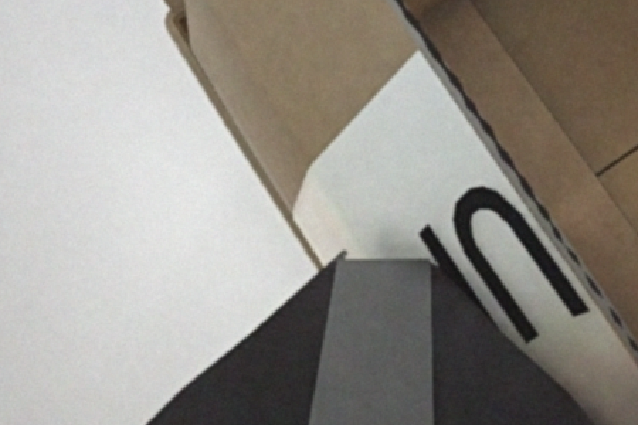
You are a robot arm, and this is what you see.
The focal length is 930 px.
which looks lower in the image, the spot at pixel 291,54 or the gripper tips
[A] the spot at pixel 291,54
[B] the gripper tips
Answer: B
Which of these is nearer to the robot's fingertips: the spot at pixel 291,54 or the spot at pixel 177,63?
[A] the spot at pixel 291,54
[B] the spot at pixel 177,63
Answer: A
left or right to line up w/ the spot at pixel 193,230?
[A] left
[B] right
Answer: A
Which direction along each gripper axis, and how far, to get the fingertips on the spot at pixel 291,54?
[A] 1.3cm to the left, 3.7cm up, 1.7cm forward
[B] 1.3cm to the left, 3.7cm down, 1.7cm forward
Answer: A
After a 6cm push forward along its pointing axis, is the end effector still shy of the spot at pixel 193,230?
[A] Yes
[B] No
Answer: A
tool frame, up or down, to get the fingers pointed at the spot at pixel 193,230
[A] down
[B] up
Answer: A
